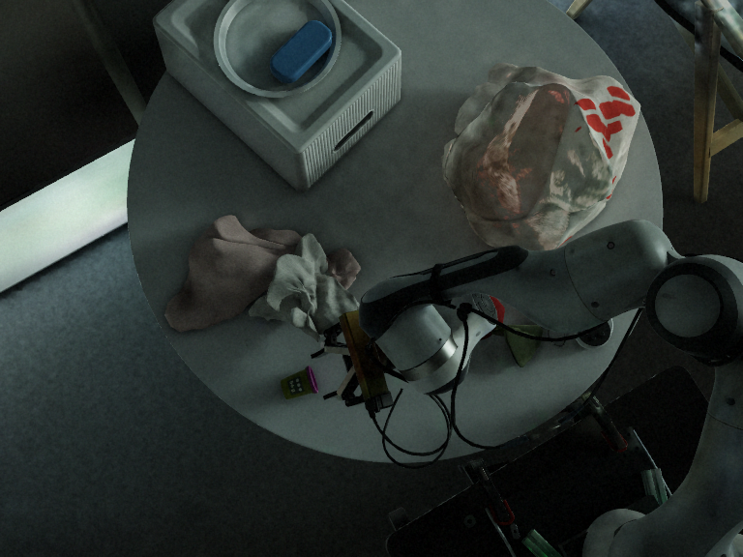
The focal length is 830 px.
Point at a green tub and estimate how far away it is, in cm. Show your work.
Pixel: (293, 381)
Edges: (281, 389), (308, 381)
Size in the image = √((308 − 281)² + (389 − 381)²) = 28 px
Physical size ≈ 4.8 cm
Distance from the camera = focal length × physical size / size in the image = 830 × 4.8 / 28 = 142.3 cm
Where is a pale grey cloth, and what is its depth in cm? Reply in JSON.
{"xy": [312, 291], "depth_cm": 142.2}
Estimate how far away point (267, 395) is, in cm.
146.1
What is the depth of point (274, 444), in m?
2.168
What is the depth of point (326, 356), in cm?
148.2
